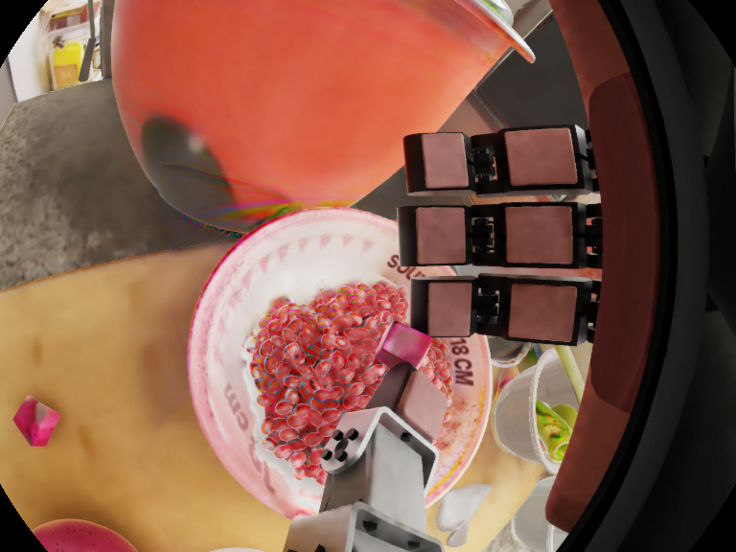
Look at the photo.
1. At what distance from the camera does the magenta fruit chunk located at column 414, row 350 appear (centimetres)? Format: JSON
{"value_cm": 11.6}
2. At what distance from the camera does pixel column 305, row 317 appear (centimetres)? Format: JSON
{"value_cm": 17.3}
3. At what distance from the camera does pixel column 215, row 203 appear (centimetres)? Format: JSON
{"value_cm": 15.2}
